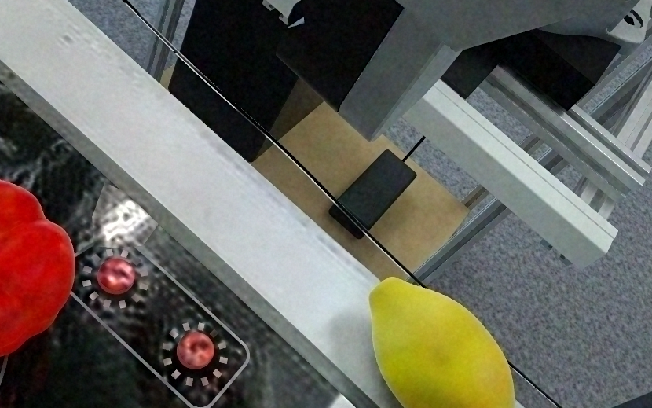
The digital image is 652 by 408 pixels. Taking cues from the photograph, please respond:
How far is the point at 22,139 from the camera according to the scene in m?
0.253

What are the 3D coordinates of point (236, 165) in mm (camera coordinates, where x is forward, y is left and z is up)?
(288, 36, 15)

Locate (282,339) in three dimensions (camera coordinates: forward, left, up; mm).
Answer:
(252, 15, -47)

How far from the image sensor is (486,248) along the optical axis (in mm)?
1196

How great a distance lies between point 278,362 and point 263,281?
32 millimetres

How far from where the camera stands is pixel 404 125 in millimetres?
1270

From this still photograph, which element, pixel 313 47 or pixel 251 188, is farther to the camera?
pixel 251 188

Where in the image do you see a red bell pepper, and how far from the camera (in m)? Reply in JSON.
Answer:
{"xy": [17, 269], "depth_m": 0.178}

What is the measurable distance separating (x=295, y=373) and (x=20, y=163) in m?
0.120

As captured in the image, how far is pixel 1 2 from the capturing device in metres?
0.285

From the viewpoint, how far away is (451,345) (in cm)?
23.6

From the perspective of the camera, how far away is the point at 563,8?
5.7 cm

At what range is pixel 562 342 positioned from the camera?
1154 millimetres

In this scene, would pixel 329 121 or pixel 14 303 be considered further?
pixel 329 121

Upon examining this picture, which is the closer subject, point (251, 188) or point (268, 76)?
point (251, 188)

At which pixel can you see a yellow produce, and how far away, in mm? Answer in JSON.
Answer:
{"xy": [428, 340], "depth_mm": 237}

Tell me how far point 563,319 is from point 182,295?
3.412 ft

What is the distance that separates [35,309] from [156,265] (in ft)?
0.228

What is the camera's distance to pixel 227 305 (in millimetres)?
251
